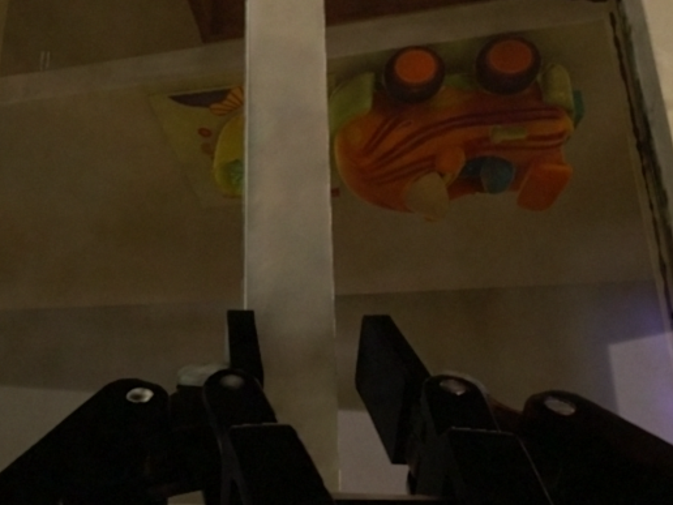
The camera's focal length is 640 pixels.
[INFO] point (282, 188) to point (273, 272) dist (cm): 2.6
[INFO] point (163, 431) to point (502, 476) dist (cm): 5.8
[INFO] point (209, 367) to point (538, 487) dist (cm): 7.1
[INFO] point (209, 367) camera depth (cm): 14.0
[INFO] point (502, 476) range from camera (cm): 10.1
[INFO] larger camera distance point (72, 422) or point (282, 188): point (282, 188)
